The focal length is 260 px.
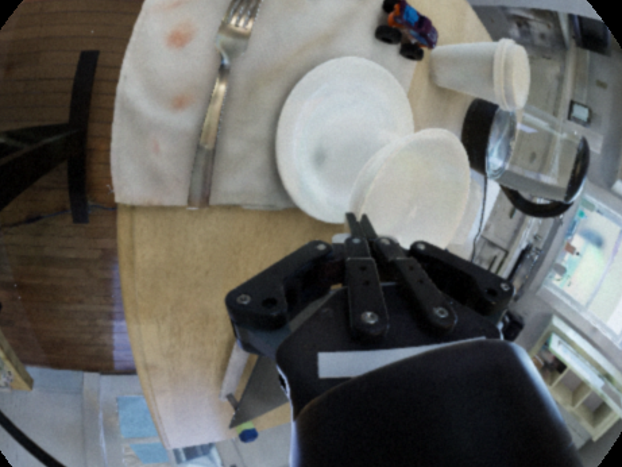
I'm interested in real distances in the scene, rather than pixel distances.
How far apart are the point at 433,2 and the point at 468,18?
105mm

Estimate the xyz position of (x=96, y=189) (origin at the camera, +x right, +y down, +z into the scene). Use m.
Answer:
(-0.899, -0.192, 0.795)

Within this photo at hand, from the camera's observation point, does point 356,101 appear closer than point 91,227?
Yes

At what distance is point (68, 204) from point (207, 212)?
42.75 inches

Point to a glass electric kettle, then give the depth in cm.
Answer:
[529,149], 25.5 cm

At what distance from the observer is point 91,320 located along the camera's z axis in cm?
99.0

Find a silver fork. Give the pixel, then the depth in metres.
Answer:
[200, 193], 0.199 metres

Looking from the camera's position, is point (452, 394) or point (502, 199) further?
point (502, 199)

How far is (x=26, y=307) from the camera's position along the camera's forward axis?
0.714m

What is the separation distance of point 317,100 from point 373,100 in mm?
70

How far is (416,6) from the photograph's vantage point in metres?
0.207

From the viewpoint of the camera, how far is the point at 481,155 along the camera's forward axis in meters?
0.335

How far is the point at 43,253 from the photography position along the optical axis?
724 millimetres

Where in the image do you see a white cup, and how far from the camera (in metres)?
[445, 61], 0.232 metres

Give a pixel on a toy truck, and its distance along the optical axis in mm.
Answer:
(421,34), 182 mm

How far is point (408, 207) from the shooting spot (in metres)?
0.238

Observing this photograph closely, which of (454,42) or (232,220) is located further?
(454,42)

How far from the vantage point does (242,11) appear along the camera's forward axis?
143mm

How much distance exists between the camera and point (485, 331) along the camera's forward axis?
0.238 feet

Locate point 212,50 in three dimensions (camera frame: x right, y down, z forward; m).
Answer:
(-0.074, -0.141, 0.150)

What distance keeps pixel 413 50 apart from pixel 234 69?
187 millimetres
